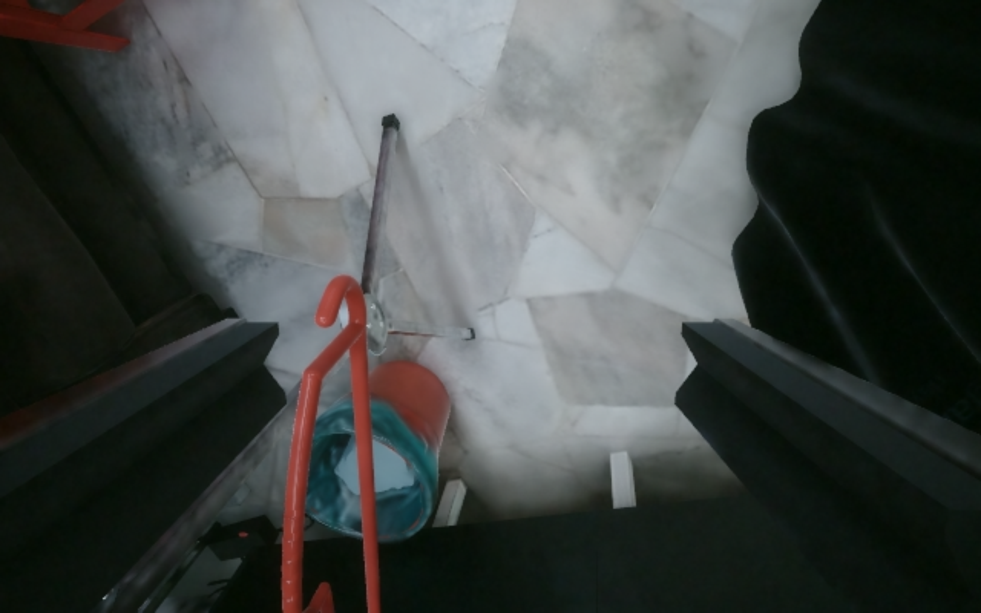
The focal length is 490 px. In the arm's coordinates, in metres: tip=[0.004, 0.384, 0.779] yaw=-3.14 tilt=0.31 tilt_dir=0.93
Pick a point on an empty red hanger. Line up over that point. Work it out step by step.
Empty red hanger: pixel (336, 350)
Where the gripper would land: (576, 100)
Offset right in the picture: about -0.070 m
Offset up in the picture: about -0.040 m
Picture right, in the arm's axes = (cos(yaw), sin(yaw)) = (cos(-3.14), sin(-3.14)) = (-1.000, -0.002)
Picture up, in the arm's axes = (-sin(yaw), cos(yaw)) = (0.002, -1.000)
Move = offset right * picture right + offset up * picture up = -0.070 * (-1.000, -0.002) + (-0.040) * (0.002, -1.000) = (0.070, 0.040) m
Target = tip + move = (0.004, 0.384) + (0.070, 0.040) = (0.074, 0.424) m
Distance to move = sqrt(0.070^2 + 0.040^2) = 0.081 m
Already lined up (within 0.02 m)? 0.081 >= 0.02, so no
